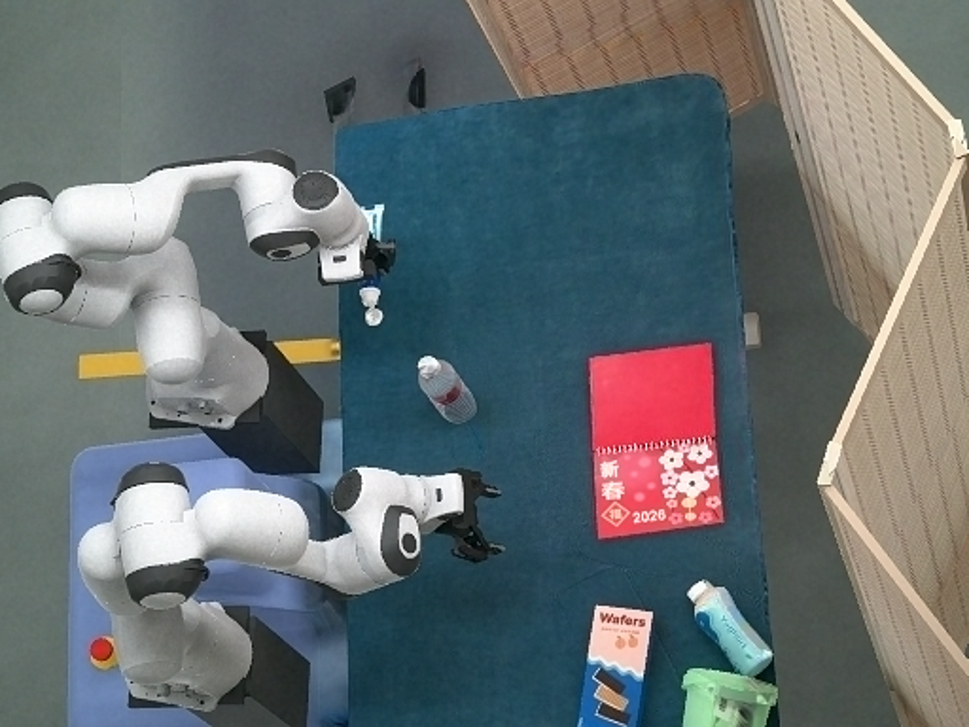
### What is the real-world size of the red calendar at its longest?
Around 32 centimeters.

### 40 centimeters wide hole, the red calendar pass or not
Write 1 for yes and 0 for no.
1

